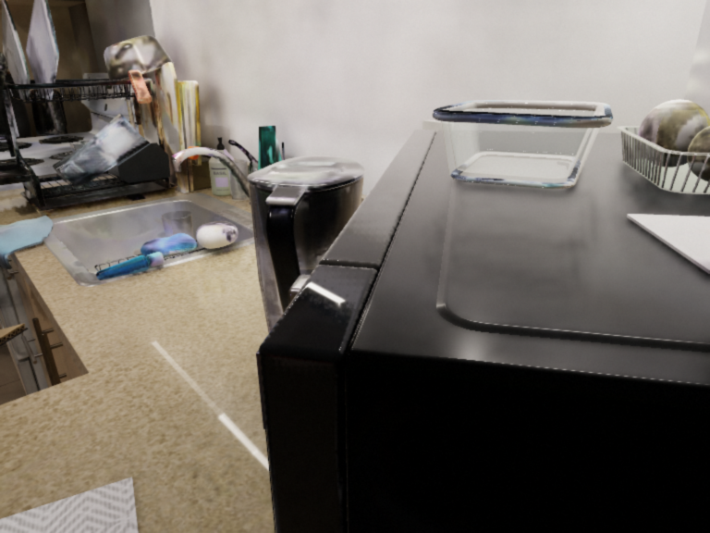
what is distance of the blue utensil seen at (140, 260) to the camera
The depth is 962 mm.
how much further is the dish rack seen at (101, 193) than the white flat slab seen at (680, 239) from the cam
It's 1294 mm farther away.
In this picture, how far from the camera is the clear glass food container seen at (504, 130)?
Roughly 333 mm from the viewpoint.
Estimate the distance that separates the clear glass food container seen at (504, 130) and the blue utensil seen at (140, 260).
Straight line: 814 mm.
